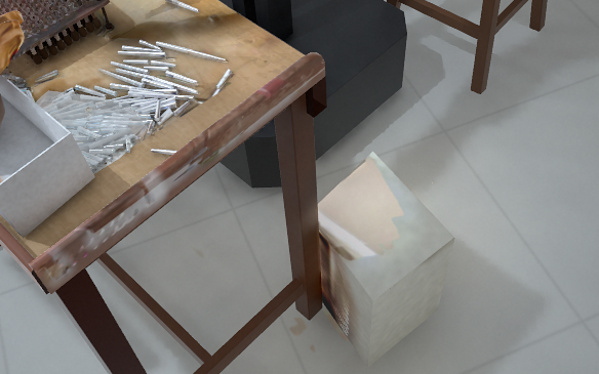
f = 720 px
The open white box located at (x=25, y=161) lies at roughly 0.970 metres from the camera.
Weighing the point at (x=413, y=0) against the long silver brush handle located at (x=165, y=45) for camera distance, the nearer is the long silver brush handle located at (x=165, y=45).
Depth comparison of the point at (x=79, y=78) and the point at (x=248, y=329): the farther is the point at (x=248, y=329).
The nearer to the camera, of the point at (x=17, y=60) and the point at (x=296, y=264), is the point at (x=17, y=60).
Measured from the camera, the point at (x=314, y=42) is 1.909 metres away.
